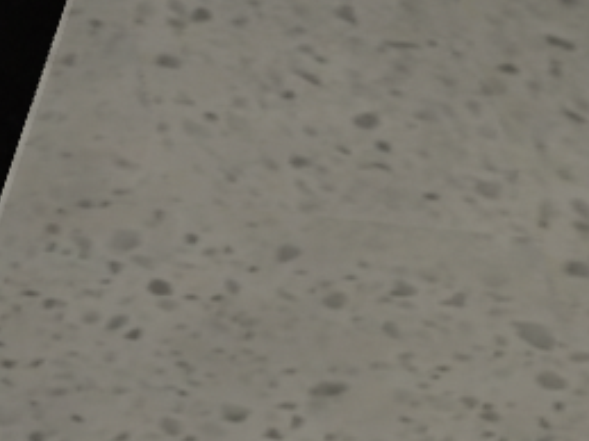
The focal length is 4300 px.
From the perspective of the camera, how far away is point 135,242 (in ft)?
2.277

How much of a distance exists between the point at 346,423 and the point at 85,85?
0.093m

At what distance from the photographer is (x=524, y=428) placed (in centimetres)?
66.0

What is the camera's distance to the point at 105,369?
0.672m

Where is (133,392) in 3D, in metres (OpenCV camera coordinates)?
(-0.025, 0.027, 0.669)

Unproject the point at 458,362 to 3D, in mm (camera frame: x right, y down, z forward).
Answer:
(26, 22, 671)

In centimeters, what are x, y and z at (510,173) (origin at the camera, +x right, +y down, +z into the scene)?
(3.5, -0.8, 70.4)

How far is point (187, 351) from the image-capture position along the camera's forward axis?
26.58 inches

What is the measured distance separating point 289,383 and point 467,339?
29mm

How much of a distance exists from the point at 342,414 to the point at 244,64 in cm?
8.6

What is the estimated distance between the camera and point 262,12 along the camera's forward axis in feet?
2.416

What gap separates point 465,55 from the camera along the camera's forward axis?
2.384ft

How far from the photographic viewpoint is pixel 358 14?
2.413 ft

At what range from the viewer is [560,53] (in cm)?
72.6

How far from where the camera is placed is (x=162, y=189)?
703 mm

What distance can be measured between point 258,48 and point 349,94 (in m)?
0.020
